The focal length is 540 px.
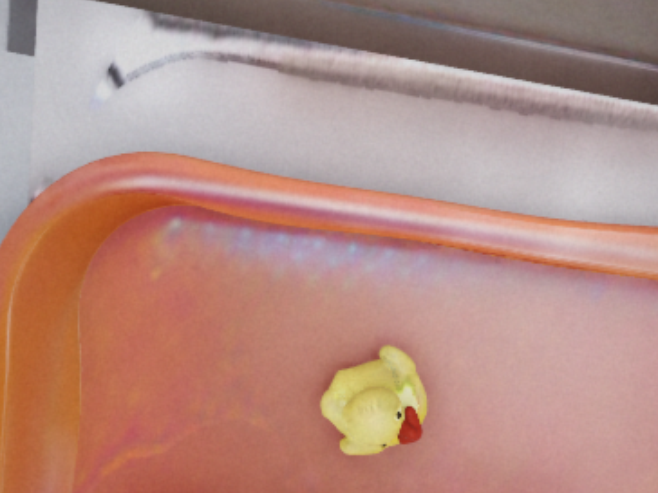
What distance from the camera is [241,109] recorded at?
0.20m

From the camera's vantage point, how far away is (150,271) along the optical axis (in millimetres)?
193

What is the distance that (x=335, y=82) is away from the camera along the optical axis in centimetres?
19.0

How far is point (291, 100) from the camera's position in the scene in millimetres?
193

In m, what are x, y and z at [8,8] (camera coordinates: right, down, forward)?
(-0.099, -0.074, 0.221)

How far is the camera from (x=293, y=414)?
0.589 ft

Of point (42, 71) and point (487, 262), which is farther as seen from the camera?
point (42, 71)

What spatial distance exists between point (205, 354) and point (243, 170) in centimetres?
6.1

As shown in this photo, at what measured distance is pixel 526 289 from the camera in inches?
6.50

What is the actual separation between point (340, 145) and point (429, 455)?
107 millimetres

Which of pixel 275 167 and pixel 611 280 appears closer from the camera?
pixel 611 280

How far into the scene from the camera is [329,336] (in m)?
0.18

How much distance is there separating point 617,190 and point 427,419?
9.9cm

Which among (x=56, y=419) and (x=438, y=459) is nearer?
(x=438, y=459)

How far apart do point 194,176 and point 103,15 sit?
2.64 inches

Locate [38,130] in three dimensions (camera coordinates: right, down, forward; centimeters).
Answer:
(-8.9, -3.4, 21.0)

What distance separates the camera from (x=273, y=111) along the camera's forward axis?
0.635 ft

